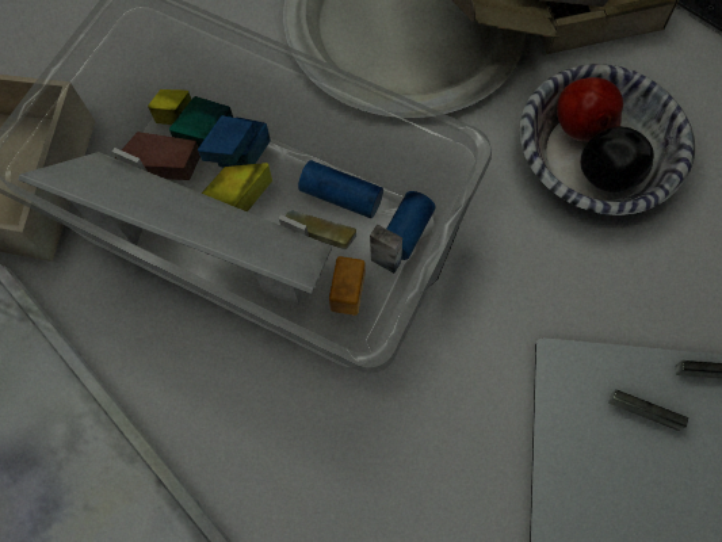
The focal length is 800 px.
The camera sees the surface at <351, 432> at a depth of 64cm.
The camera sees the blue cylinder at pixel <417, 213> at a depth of 67cm.
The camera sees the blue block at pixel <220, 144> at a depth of 68cm.
